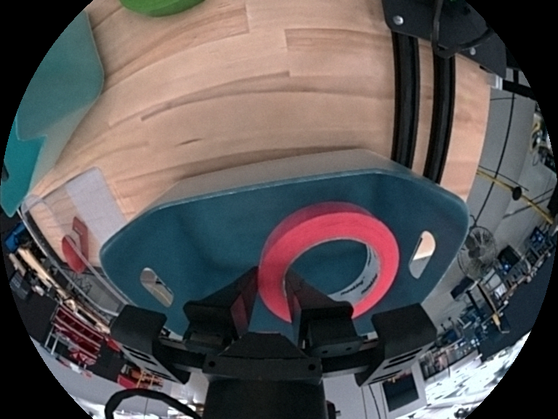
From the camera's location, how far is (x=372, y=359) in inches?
2.72

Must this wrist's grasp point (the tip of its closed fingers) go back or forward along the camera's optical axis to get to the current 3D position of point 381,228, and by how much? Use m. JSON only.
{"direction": "back", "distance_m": 0.035}

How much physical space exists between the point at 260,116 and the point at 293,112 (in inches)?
1.18

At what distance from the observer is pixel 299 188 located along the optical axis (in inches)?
7.95

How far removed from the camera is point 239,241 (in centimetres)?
24.5

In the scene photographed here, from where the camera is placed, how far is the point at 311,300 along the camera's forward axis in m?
0.094

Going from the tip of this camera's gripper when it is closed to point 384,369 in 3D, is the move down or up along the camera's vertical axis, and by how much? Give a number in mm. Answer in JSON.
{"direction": "down", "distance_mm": 30}

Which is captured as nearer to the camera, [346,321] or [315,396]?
[315,396]

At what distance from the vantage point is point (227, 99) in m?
0.150

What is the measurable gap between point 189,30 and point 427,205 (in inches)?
10.02

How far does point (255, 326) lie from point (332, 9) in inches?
13.51

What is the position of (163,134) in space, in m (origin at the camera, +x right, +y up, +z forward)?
(-0.119, 0.077, 0.163)

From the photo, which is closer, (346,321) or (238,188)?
(346,321)

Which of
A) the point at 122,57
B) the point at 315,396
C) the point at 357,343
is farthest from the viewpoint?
the point at 122,57

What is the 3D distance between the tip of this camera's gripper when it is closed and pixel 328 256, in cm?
12.5

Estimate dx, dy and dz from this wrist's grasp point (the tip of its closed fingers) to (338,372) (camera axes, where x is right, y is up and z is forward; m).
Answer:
(0.035, -0.031, -0.090)

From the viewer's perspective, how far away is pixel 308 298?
9.6 centimetres

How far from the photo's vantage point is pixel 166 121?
0.156 metres

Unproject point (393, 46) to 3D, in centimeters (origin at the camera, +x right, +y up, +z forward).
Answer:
(10.7, 15.3, 11.1)

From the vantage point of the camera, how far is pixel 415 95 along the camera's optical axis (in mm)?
126

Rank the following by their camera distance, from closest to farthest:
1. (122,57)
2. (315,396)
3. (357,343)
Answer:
(315,396) < (357,343) < (122,57)

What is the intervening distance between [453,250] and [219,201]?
0.229 meters

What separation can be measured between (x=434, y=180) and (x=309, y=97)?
0.563 feet

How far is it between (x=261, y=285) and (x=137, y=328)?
9.5cm

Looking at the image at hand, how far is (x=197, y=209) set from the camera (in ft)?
0.705

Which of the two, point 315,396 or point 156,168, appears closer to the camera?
point 315,396

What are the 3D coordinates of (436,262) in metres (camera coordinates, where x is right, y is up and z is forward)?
(0.133, -0.045, 0.121)
